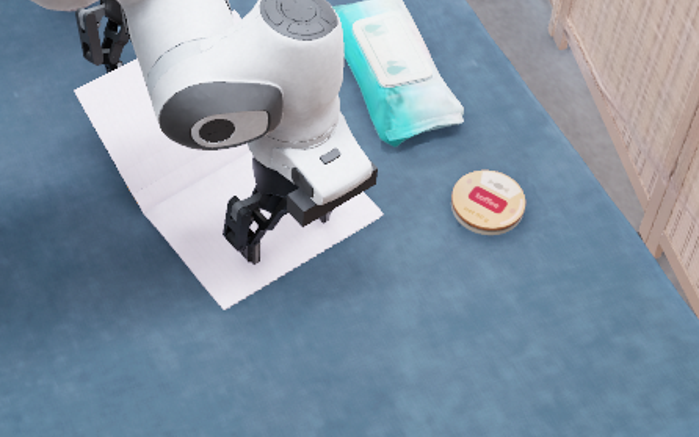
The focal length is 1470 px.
Compare point (188, 204) with point (307, 177): which one is closer to the camera?
point (307, 177)
Of point (149, 138) and point (690, 35), which lies nearer to the camera?
point (149, 138)
Measure how far the round tin near (505, 199) and point (690, 35) are from each other. Answer in feet. Number only.
2.4
